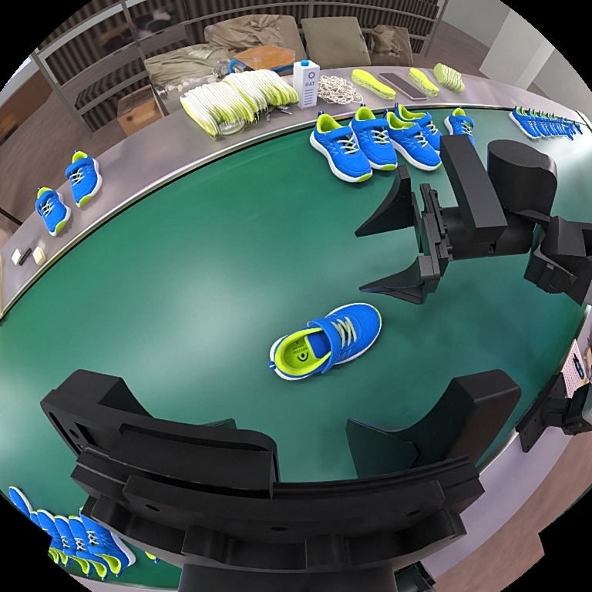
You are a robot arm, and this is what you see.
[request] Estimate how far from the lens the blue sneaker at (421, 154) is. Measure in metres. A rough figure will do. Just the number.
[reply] 0.42
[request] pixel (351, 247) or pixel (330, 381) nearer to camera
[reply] pixel (330, 381)
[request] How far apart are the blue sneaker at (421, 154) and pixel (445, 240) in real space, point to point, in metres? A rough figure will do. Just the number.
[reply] 0.37
